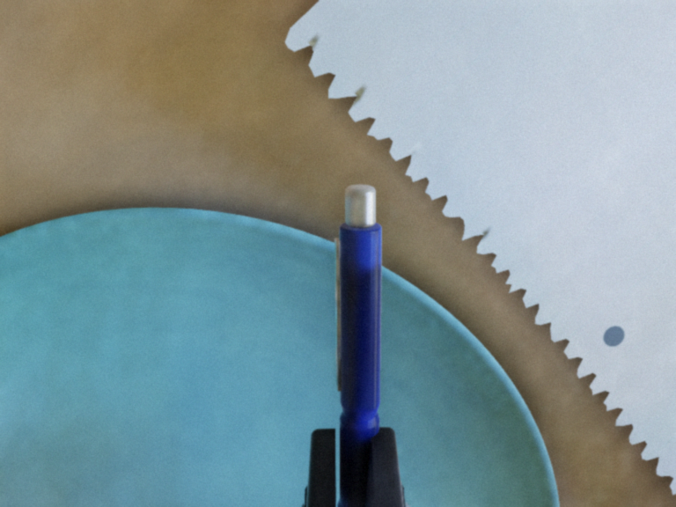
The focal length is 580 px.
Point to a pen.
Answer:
(362, 371)

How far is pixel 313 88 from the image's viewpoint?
0.183 m

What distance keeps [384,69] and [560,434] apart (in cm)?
15.3

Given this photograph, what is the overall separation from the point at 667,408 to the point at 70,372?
0.204 metres

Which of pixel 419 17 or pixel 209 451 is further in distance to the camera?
pixel 209 451

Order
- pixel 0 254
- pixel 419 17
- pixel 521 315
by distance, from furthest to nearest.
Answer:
pixel 521 315 > pixel 0 254 > pixel 419 17

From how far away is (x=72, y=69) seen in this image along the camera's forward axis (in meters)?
0.182

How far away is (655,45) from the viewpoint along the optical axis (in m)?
0.154

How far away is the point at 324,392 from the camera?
0.683 feet

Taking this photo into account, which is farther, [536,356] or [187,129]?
[536,356]

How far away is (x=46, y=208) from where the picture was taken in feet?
0.640

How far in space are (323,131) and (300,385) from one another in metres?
0.090

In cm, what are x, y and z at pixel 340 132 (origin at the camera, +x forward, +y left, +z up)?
(18.6, -0.1, 3.9)

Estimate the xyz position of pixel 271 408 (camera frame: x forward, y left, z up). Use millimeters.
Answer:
(211, 24, -56)

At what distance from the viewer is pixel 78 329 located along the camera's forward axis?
0.199 meters

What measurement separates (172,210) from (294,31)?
64 millimetres

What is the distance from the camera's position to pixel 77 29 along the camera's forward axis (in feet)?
0.584

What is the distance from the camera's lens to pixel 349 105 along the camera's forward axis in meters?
0.184
